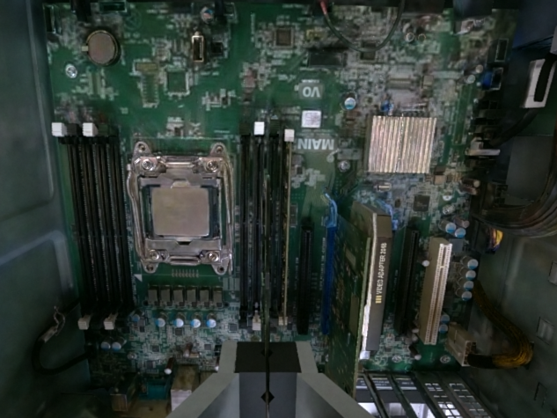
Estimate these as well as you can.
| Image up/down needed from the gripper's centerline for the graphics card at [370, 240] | Up. |
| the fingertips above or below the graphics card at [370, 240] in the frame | Below. |
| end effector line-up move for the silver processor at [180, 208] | Left: 59 millimetres, up: 24 millimetres. |
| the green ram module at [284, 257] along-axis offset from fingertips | 114 millimetres. |
